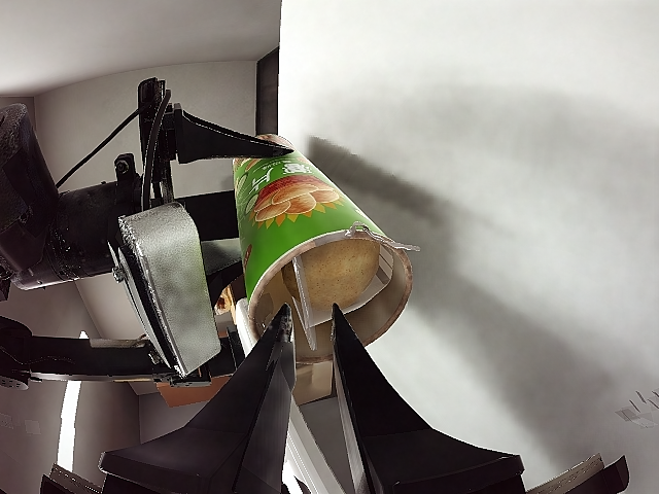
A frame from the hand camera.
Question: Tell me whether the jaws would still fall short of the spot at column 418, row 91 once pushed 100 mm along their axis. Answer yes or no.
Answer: no

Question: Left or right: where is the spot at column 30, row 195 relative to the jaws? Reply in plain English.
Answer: The lateral correction needed for the spot at column 30, row 195 is to the left.

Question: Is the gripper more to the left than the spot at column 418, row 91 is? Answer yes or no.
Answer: yes

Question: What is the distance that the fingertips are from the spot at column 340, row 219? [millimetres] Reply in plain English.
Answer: Right now, the spot at column 340, row 219 is 39 mm from the gripper tips.

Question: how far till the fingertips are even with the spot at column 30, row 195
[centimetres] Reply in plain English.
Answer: The gripper's remaining advance to be level with the spot at column 30, row 195 is 1.2 cm.

